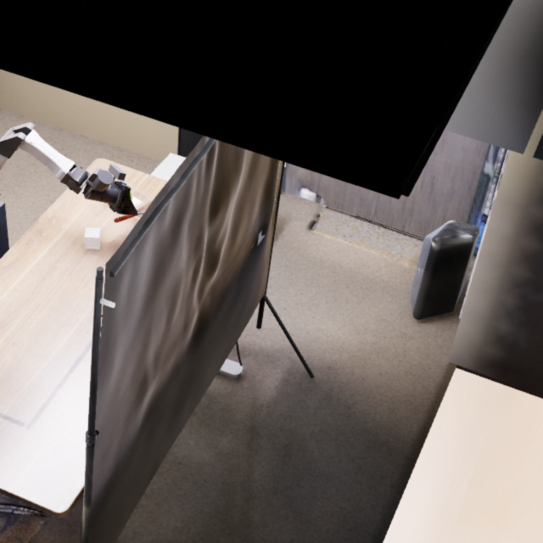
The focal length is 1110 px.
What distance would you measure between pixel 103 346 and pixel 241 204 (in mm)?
1121

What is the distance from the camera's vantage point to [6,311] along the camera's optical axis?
3.663 metres

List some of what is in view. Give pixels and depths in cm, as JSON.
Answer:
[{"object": "white cube", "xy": [94, 243], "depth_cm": 390.6}, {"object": "dark upright box", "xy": [442, 265], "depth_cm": 486.3}]

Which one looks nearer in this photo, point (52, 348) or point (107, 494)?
point (107, 494)

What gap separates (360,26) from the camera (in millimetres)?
2092

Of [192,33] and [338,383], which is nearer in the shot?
[192,33]

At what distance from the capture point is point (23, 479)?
125.37 inches

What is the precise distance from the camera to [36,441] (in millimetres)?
3287

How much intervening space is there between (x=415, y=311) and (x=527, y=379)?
1.920 ft

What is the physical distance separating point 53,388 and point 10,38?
66.54 inches

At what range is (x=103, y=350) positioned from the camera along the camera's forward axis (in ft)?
9.098

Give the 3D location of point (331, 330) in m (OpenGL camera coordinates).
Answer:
(0.267, -0.263, -4.960)

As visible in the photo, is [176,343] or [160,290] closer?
[160,290]

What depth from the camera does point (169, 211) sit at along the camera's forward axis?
2.942 meters

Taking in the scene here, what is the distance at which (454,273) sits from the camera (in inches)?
193.89

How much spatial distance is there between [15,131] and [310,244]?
6.420ft

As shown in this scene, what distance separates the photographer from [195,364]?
386.0cm

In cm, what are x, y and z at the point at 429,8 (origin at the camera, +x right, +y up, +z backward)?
(30.8, 51.3, -216.8)
